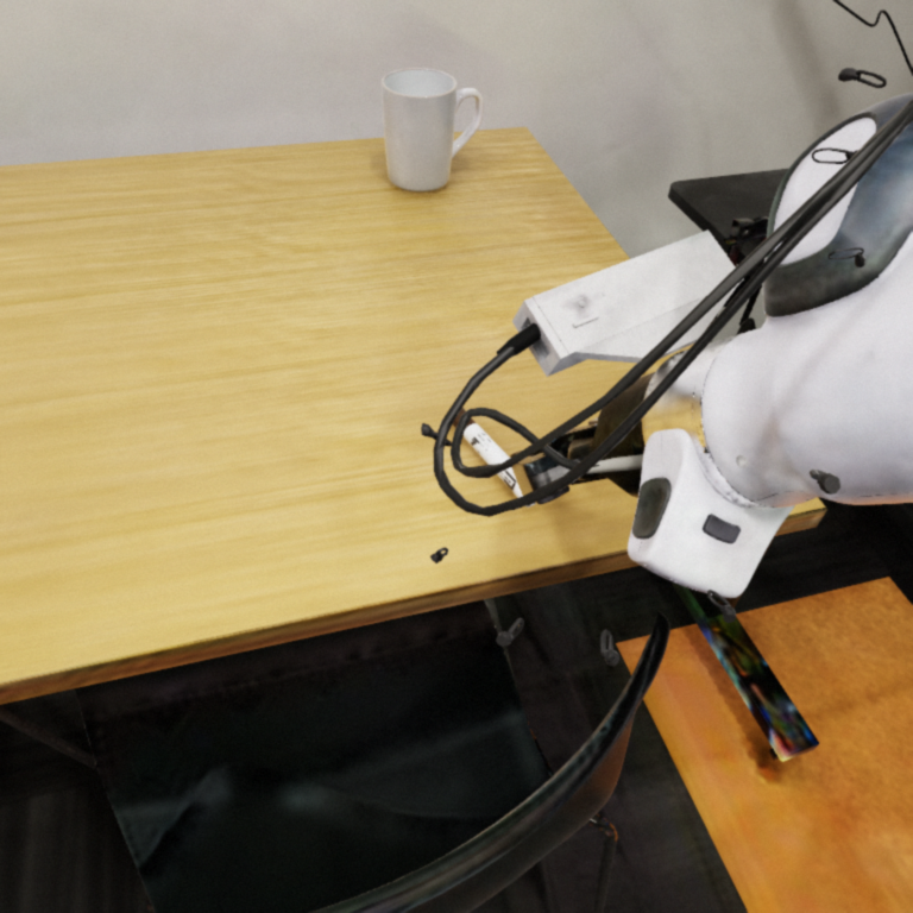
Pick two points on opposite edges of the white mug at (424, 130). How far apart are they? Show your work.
Actual span ~ 12.3 cm
Edges: (384, 130), (477, 130)
Span in pixels = 477 - 384 = 93 px
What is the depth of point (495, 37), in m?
1.174
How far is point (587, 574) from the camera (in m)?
0.593
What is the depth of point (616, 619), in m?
1.452
